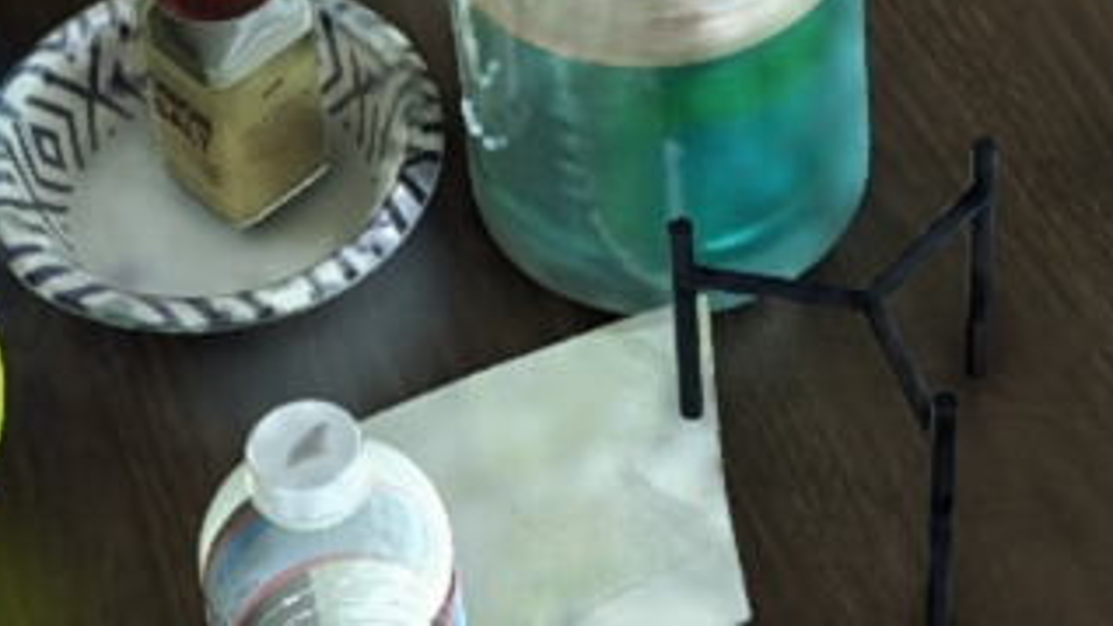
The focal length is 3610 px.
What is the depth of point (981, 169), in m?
1.060
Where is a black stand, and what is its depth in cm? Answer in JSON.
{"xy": [981, 239], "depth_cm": 108.4}
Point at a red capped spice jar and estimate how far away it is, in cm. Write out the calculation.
Position in the image: (232, 138)
Opposite edges: (154, 114), (321, 92)
Size in the image = √((321 − 154)² + (114 − 92)²) = 168 px
Actual size ≈ 5.4 cm
Depth = focal length × actual size ÷ size in the image = 3610 × 5.4 ÷ 168 = 116.0 cm
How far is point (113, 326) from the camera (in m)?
1.159
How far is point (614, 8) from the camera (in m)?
1.046
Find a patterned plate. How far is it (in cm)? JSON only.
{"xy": [113, 225], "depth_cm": 118.3}
